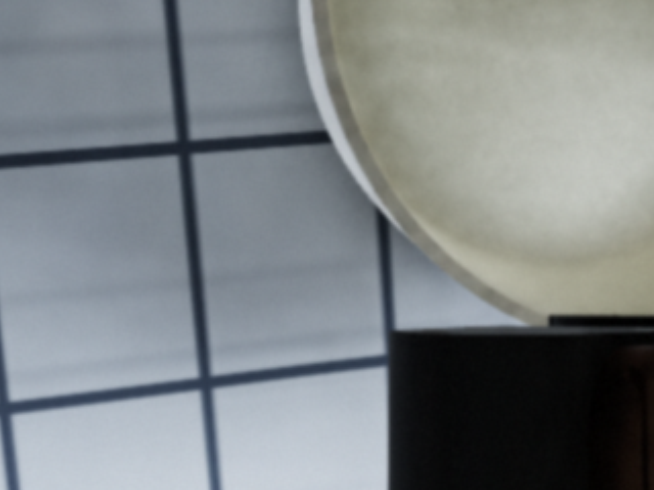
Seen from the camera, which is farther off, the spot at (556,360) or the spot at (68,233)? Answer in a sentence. Of the spot at (556,360) and the spot at (68,233), the more distant from the viewpoint is the spot at (68,233).
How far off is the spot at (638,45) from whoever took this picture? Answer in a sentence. Along the camera's viewing axis, the spot at (638,45) is 184 mm out.
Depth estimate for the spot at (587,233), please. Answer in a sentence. In camera coordinates, the spot at (587,233) has a depth of 183 mm.
